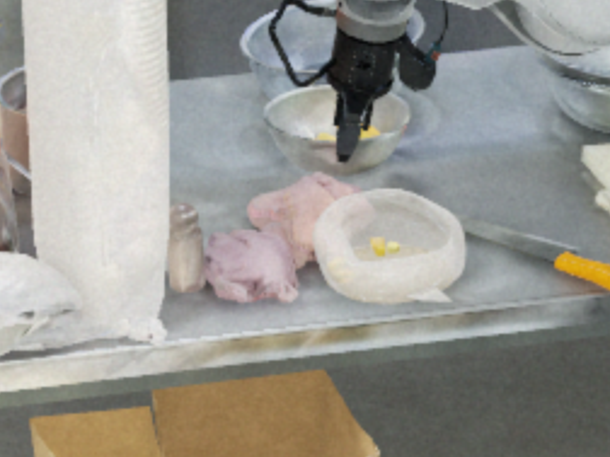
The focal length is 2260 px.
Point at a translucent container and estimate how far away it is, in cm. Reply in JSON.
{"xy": [335, 235], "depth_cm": 244.1}
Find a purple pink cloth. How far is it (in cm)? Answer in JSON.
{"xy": [262, 267], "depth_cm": 242.7}
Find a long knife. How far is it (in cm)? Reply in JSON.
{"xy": [557, 257], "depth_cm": 245.5}
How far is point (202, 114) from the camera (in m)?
2.898
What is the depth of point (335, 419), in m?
2.581
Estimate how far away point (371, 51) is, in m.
2.384
